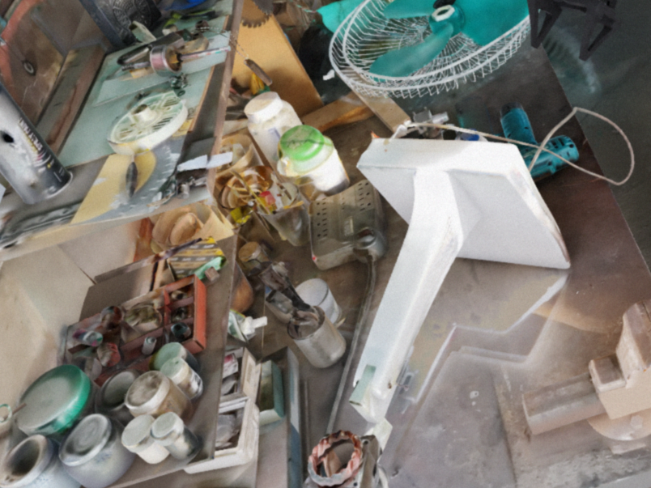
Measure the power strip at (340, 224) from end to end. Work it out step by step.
Actual size ≈ 12.7 cm
Opposite edges: (309, 228), (382, 220)
Apparent size = √((382 - 309)² + (228 - 220)²) = 73 px
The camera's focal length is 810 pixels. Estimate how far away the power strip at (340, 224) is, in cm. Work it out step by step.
Distance from the camera = focal length × actual size / apparent size = 810 × 12.7 / 73 = 140.9 cm
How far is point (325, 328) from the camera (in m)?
1.140
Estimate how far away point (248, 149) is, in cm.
148.6
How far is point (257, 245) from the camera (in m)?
1.333
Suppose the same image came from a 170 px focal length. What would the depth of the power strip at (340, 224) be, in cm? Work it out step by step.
Distance from the camera = focal length × actual size / apparent size = 170 × 12.7 / 73 = 29.6 cm
